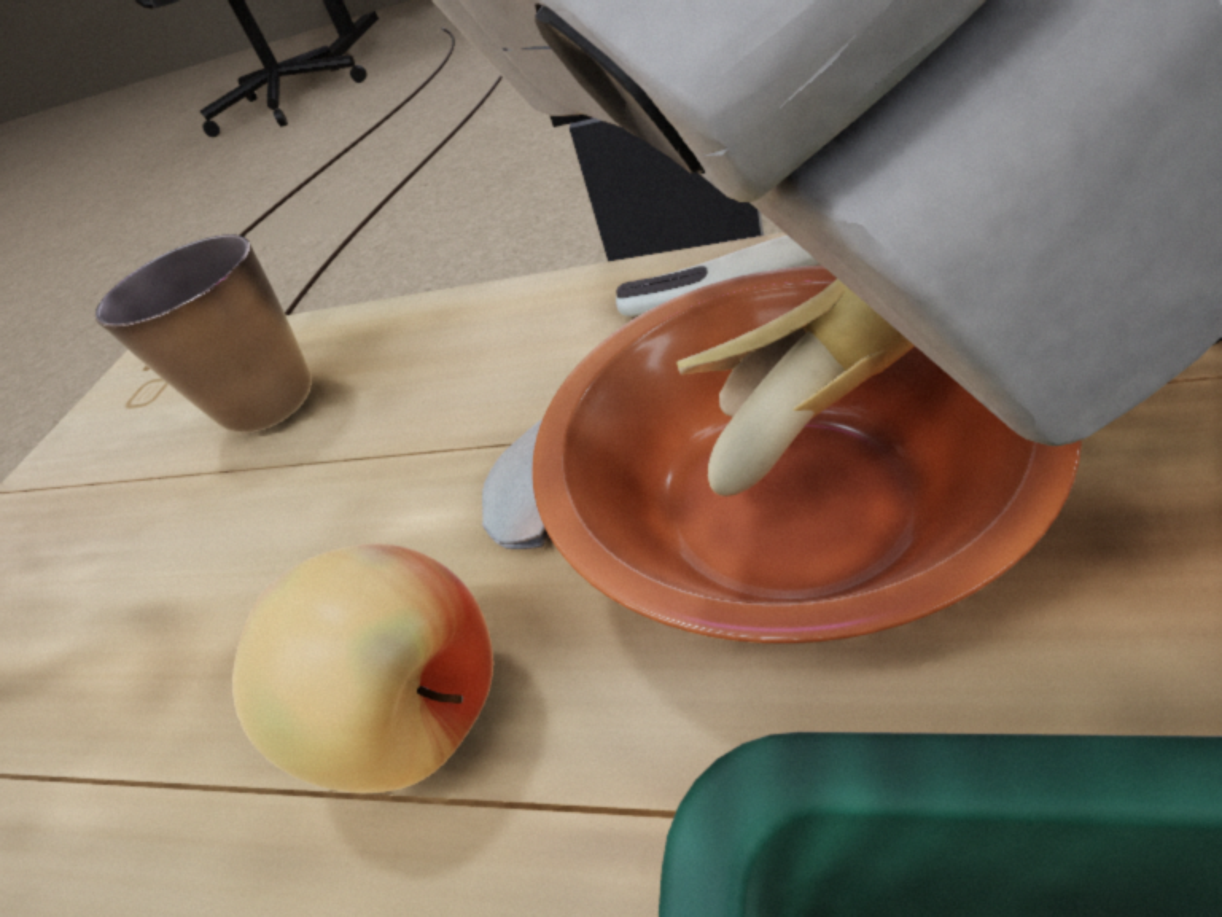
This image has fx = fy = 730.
Q: I'd like to know the distance between the brown cup at (236, 331) and the banana at (856, 346).
A: 0.278 m
Q: wondering how long the brown cup at (236, 331) is
A: 0.099 m
Q: So which is further, the brown cup at (236, 331) or the banana at (856, 346)?
A: the brown cup
